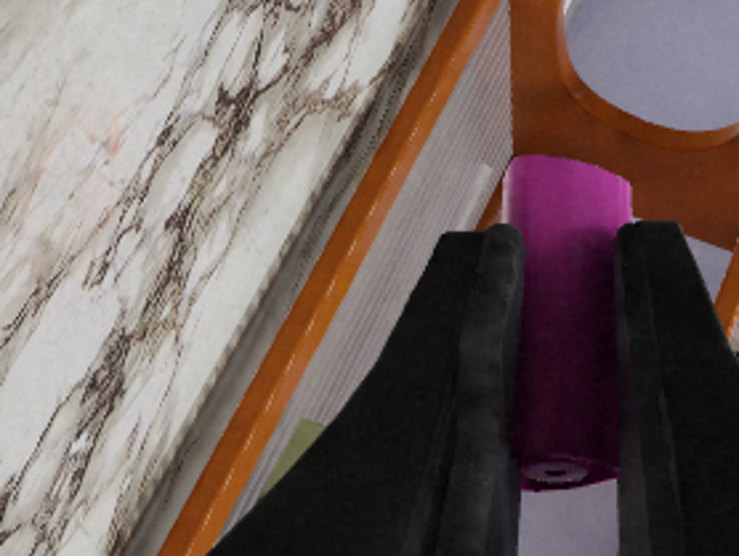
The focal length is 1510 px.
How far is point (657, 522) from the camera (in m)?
0.103
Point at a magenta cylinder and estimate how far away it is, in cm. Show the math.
Pixel: (570, 299)
Opposite edges: (566, 156), (566, 489)
Apparent span = 489 - 156 = 333 px
True span ≈ 3.2 cm
Depth = focal length × true span / apparent span = 1510 × 3.2 / 333 = 14.5 cm
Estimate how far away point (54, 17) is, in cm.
34.9
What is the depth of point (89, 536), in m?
0.469
